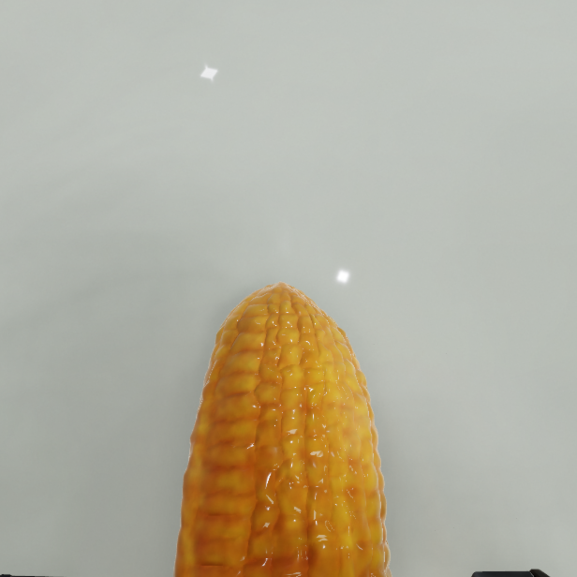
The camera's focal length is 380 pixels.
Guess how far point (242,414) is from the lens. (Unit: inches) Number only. 2.7
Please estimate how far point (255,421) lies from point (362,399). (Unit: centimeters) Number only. 2.3
